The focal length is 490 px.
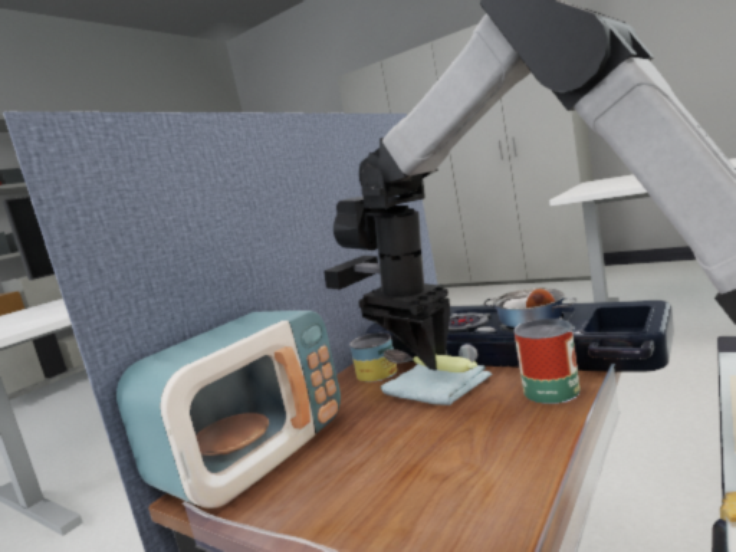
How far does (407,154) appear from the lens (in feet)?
1.825

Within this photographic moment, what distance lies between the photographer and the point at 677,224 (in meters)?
0.403

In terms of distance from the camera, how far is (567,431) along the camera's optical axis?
511mm

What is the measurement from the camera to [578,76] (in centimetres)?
40.3

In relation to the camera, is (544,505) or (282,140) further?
(282,140)

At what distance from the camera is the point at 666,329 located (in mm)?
616

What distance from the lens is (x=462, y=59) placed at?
19.27 inches

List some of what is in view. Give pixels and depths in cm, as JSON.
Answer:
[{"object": "red tomato sauce can", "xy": [538, 370], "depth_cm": 56.9}, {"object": "green handled spoon", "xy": [450, 364], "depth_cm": 62.9}]

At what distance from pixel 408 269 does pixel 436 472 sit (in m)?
0.243

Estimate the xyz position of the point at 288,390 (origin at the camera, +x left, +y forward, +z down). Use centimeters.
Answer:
(9.4, 57.8, 13.4)

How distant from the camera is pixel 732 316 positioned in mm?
385

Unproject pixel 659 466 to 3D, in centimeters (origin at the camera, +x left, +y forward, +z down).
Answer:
(-85.6, 145.1, 56.0)

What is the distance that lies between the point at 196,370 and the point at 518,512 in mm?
319

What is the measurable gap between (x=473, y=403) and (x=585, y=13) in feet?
1.413

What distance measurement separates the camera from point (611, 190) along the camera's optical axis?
2.190 meters

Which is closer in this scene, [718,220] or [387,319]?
[718,220]

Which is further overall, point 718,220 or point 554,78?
point 554,78

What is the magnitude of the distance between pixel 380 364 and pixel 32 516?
6.135 ft
